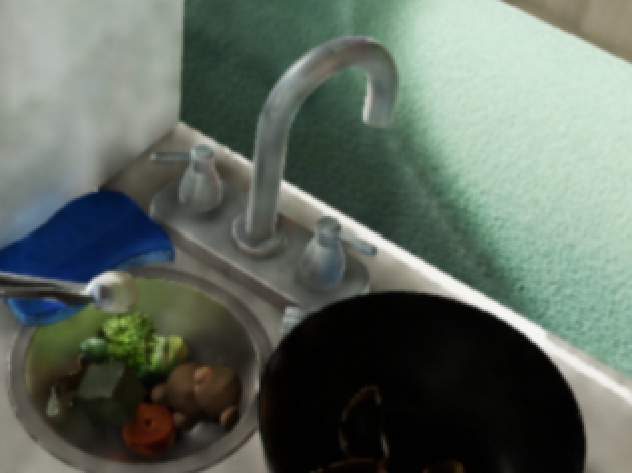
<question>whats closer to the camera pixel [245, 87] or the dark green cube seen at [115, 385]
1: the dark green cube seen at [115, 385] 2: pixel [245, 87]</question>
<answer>1: the dark green cube seen at [115, 385]</answer>
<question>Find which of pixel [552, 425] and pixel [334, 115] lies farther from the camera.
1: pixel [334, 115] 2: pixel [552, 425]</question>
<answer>1: pixel [334, 115]</answer>
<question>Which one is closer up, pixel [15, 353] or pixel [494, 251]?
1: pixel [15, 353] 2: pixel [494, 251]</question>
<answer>1: pixel [15, 353]</answer>
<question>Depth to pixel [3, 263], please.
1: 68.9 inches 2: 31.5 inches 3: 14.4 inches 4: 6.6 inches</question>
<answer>2: 31.5 inches</answer>
